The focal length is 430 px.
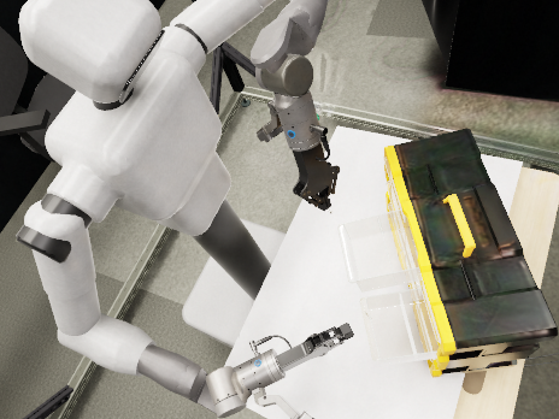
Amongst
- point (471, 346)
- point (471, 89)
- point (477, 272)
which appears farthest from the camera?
point (471, 89)

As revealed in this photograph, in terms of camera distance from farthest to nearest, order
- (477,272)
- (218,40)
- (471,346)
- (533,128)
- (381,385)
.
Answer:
(533,128) → (381,385) → (218,40) → (477,272) → (471,346)

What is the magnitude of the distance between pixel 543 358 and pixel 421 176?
1.153m

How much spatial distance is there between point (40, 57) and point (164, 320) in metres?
1.584

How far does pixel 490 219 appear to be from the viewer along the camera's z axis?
73.6 cm

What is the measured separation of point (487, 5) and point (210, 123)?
1511 mm

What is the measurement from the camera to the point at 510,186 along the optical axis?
1.085 m

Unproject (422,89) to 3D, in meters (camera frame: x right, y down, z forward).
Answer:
(0.708, -0.602, 2.202)

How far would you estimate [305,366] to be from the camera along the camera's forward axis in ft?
3.253

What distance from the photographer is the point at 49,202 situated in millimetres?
653

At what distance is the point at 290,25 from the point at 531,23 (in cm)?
157.4

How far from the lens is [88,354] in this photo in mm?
831

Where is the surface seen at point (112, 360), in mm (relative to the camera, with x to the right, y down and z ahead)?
(-321, 289, 812)

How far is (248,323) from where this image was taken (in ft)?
3.505

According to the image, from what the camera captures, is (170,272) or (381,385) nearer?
(381,385)

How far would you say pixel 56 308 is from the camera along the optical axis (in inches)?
30.34

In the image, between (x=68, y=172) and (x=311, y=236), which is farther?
(x=311, y=236)

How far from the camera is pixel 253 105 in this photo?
7.933 ft

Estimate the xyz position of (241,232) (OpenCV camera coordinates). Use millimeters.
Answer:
(-105, 63, 1162)

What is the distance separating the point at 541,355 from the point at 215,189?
1343 millimetres

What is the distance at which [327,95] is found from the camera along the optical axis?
2.326 m

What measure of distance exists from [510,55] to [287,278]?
149.3 cm
